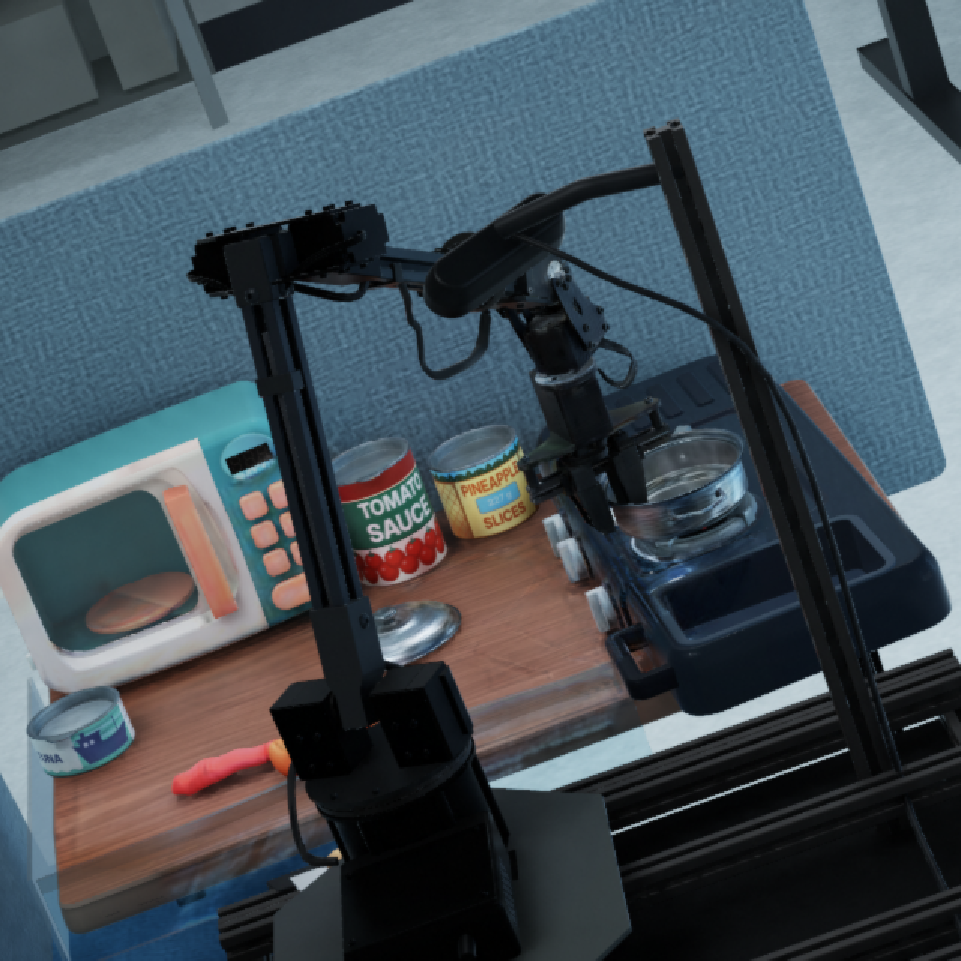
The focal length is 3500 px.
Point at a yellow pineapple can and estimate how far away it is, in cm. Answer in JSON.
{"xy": [487, 482], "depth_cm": 245.1}
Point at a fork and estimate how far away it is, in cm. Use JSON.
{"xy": [224, 768], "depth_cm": 222.8}
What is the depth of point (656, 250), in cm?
251.6
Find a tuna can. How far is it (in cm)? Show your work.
Position in the image: (65, 727)
Endpoints: (36, 752), (126, 711)
Span in pixels = sqrt((126 - 36)^2 + (752 - 711)^2) = 99 px
Actual span ≈ 6.5 cm
Depth = focal length * actual span / span in pixels = 3500 * 6.5 / 99 = 229.8 cm
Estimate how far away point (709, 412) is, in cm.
243.2
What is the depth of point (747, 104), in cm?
249.3
